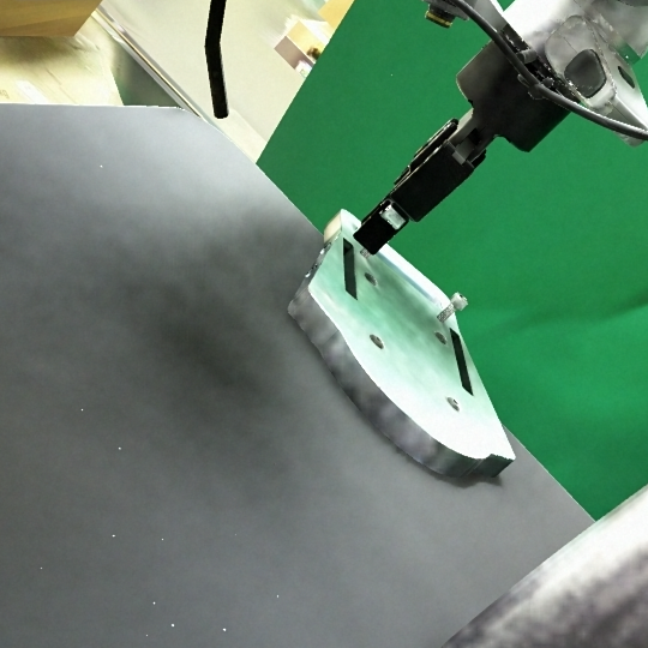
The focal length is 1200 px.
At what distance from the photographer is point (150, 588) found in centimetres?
44.7

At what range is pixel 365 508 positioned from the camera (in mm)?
632

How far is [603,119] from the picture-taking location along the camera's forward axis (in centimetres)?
74.2

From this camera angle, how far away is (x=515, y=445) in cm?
90.1

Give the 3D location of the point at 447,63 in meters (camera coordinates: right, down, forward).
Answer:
(0.128, -0.271, 1.247)

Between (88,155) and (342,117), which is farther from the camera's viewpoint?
(342,117)

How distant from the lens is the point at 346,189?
4.307 ft

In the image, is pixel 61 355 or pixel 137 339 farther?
pixel 137 339

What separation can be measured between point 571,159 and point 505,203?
76 mm

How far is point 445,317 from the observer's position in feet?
3.001

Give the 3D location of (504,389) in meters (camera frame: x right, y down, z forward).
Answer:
(0.162, 0.059, 1.071)

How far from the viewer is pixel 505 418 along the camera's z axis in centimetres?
105.9

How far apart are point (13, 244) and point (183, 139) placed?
1.018ft

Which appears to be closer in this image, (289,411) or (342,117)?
(289,411)

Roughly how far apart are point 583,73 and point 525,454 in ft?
0.955

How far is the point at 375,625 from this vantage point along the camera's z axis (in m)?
0.549

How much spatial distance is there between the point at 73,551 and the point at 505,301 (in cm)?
72.9

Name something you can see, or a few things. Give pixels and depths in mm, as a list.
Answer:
- metal plate [397, 355]: 783 mm
